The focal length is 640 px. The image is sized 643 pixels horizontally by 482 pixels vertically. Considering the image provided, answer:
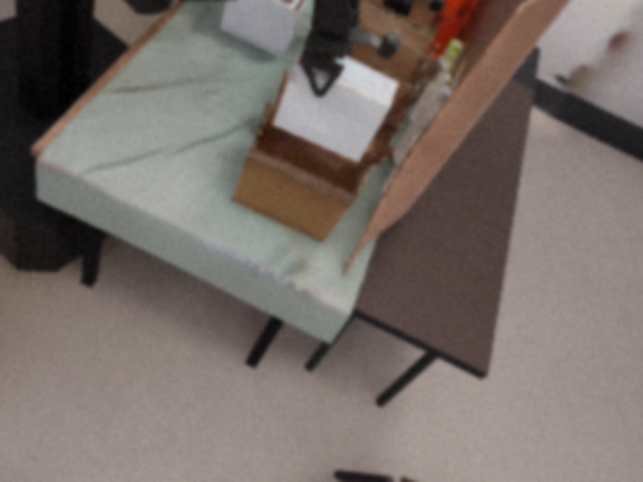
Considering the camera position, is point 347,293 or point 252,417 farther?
point 252,417

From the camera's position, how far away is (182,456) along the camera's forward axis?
1.470 meters

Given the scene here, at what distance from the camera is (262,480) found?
150.1 centimetres

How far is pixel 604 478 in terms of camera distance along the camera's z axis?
182.5cm

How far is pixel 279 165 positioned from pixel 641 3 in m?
1.873

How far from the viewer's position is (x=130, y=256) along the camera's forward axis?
1.711m

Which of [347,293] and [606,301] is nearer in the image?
[347,293]

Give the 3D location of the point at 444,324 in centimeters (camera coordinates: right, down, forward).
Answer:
(24.1, 16.4, 127.8)

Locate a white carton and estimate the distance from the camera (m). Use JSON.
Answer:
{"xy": [359, 112], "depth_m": 1.047}

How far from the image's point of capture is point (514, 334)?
6.596ft

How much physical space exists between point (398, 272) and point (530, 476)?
817mm

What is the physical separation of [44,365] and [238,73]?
0.816 metres

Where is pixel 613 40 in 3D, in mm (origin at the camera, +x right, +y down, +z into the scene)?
(1115, -770, 2471)

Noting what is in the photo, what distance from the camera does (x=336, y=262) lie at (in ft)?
4.183

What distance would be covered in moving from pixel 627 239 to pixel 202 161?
1826mm

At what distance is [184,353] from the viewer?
5.282 ft

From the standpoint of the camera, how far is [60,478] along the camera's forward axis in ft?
4.459
